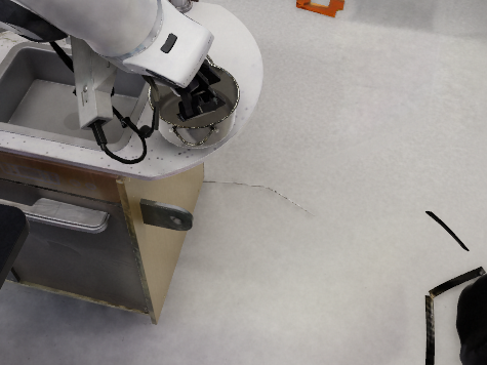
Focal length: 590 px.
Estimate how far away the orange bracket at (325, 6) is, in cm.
191.8
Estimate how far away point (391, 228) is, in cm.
142.0
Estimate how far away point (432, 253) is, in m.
1.38
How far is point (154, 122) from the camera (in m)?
0.64
